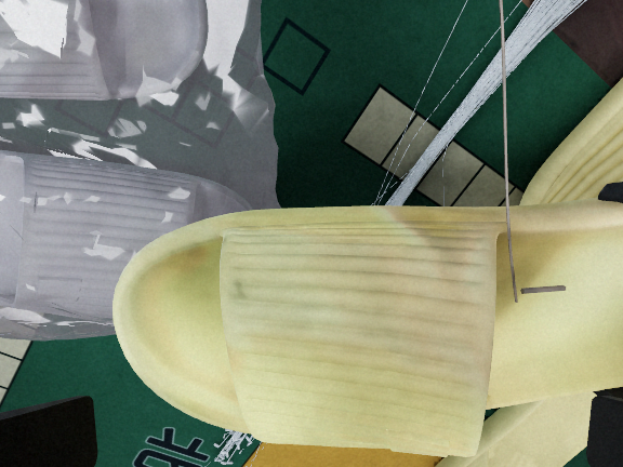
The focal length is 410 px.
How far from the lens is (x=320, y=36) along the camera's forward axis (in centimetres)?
24.1

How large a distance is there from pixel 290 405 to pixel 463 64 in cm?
22.6

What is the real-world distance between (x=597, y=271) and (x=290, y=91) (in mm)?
187

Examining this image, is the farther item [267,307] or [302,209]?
[302,209]

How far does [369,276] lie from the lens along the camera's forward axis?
114 millimetres

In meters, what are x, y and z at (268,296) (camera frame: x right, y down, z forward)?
(-0.012, 0.018, 0.120)

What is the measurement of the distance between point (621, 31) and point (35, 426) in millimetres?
343

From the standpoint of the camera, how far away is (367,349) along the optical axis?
0.113 m

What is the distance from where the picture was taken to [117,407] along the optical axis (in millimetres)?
340

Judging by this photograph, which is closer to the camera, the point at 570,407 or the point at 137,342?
the point at 137,342

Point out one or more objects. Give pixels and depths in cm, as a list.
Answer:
- yellow slipper (265,317): 12.1 cm

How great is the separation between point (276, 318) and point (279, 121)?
6.63 inches

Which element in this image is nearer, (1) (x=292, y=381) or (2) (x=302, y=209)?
(1) (x=292, y=381)

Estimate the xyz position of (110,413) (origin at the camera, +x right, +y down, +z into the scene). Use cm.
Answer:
(-16.4, 14.8, 34.2)

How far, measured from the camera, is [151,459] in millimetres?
367

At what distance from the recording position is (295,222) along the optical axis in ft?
0.458

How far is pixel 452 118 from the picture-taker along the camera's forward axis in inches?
10.22

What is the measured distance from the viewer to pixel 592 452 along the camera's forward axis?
79mm
